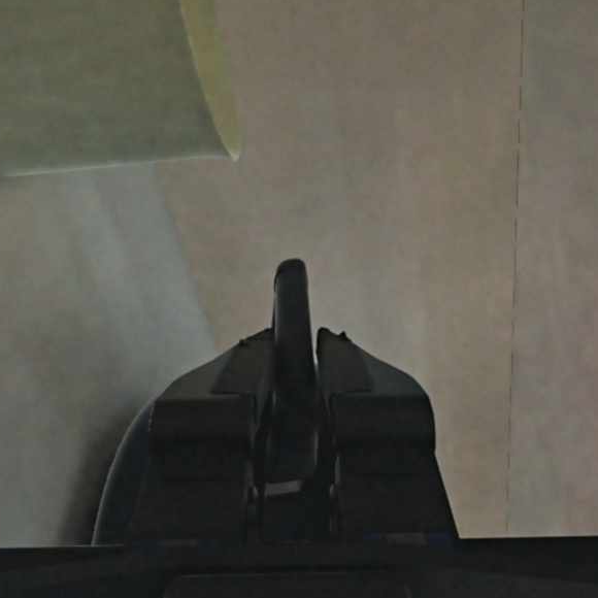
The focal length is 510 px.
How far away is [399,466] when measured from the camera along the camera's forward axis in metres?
0.09

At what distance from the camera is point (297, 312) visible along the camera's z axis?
162 mm

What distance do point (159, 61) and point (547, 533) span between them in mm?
529

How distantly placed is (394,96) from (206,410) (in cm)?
35.0

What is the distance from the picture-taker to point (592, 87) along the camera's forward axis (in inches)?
11.28

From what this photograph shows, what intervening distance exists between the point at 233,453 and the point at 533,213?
375 mm

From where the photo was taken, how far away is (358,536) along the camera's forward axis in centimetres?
7.5

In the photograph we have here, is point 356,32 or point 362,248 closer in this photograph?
point 356,32

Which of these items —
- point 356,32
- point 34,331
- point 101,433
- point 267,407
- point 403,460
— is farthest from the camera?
point 356,32

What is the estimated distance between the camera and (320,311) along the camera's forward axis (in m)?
0.47

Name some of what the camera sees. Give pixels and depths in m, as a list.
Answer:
- pale green beaker (53,25): 0.154 m

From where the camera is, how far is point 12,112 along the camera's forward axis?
0.546ft

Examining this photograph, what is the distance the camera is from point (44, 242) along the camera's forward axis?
22.8 cm

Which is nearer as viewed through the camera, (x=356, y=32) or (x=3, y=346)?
(x=3, y=346)

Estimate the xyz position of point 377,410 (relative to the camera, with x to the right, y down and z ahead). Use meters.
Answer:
(0.014, 0.020, 0.092)

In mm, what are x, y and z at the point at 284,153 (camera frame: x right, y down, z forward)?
(-11, -115, 403)

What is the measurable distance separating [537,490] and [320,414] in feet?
1.26

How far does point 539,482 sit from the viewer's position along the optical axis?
484 mm
